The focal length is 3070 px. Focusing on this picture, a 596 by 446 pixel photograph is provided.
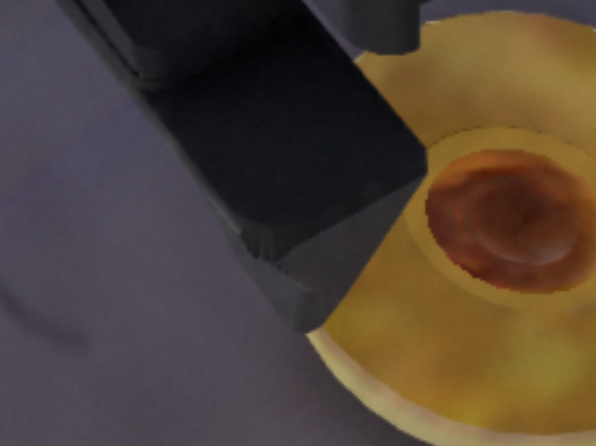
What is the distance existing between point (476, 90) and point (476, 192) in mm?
15

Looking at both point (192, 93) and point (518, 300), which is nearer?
point (192, 93)

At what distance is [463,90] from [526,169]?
0.55 inches

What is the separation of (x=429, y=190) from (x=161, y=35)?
102 mm

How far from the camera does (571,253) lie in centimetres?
40.1

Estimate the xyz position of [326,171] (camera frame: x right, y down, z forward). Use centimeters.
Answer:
(0.3, -0.5, 30.7)

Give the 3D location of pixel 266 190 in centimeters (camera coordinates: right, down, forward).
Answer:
(-0.3, -0.3, 30.6)

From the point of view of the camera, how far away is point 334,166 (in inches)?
12.09

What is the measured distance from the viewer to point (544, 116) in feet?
1.345

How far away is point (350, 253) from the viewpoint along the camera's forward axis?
1.094 ft

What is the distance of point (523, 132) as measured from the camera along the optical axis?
16.11 inches

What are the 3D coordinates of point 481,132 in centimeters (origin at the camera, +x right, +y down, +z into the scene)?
(2.4, -1.2, 40.9)

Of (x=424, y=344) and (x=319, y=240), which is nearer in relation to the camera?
(x=319, y=240)

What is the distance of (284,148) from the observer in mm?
309

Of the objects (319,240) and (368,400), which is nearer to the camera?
(319,240)

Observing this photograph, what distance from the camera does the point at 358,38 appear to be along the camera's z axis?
0.965ft

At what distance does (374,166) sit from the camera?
30.7 centimetres

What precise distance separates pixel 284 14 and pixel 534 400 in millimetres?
92

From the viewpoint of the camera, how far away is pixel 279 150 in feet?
1.012

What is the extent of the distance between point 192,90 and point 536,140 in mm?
105

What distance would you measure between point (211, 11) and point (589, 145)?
110 millimetres
